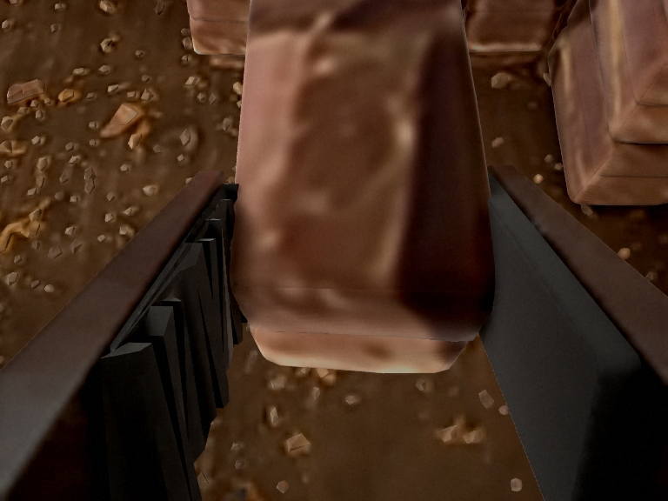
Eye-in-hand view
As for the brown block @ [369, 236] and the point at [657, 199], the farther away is the point at [657, 199].
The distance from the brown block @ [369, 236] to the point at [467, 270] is 0.013 m.
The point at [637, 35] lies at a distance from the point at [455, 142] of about 0.087 m.
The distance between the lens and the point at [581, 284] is 0.050 m.
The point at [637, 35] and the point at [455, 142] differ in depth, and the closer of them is the point at [455, 142].
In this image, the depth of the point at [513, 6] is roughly 0.174 m.
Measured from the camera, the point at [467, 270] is 0.068 m away.
